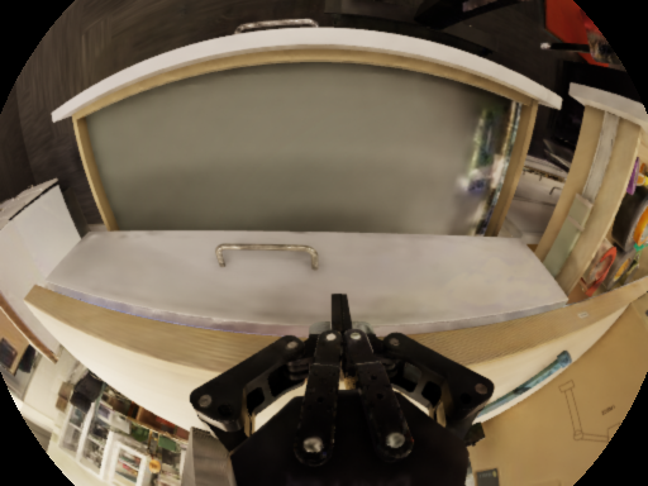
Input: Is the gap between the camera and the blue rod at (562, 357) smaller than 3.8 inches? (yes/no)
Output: No.
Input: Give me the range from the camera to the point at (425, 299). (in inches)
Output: That's 8.3 inches.
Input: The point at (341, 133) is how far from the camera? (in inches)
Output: It's about 10.6 inches away.
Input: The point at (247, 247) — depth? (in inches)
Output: That's 8.9 inches.
